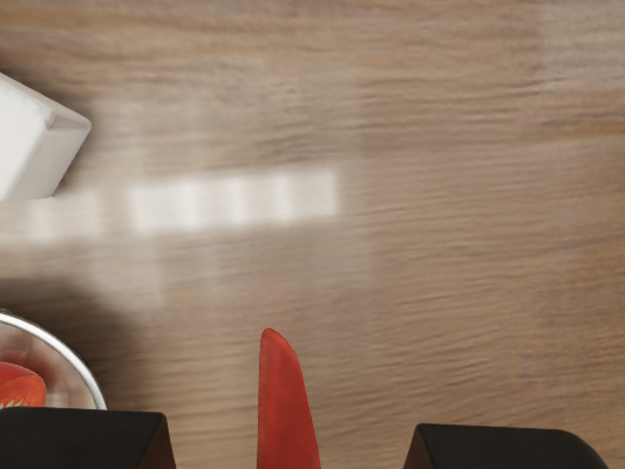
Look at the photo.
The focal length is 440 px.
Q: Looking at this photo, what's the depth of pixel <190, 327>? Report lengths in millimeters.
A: Around 191 millimeters.
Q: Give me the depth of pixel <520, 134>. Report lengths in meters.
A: About 0.20 meters.
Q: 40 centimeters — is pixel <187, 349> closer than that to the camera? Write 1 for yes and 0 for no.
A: 1
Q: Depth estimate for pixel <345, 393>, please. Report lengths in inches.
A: Close to 8 inches.
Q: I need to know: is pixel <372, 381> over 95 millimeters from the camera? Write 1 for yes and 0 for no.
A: 1
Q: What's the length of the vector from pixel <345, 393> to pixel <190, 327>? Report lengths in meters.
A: Roughly 0.08 meters.
